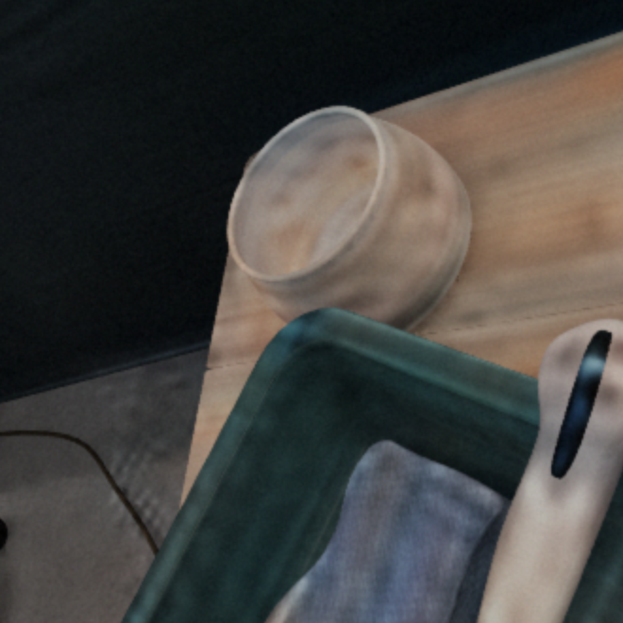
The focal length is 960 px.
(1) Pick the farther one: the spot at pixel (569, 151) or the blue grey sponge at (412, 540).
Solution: the spot at pixel (569, 151)
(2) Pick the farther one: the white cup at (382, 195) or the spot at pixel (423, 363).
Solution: the white cup at (382, 195)
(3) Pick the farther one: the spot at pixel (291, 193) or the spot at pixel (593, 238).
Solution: the spot at pixel (291, 193)
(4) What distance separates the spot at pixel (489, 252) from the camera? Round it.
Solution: 0.46 meters
